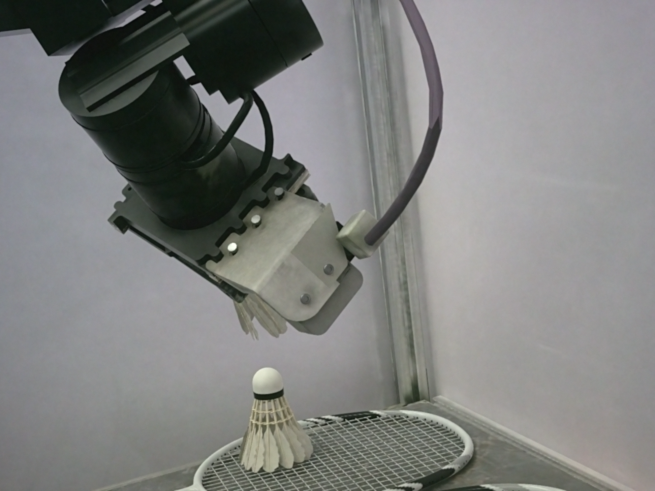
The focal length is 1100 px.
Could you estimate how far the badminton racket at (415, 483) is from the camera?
It's about 87.8 cm away.
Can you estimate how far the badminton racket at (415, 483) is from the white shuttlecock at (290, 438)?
Best guess: 12.7 cm.
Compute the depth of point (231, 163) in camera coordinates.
Maybe 59.4 cm.
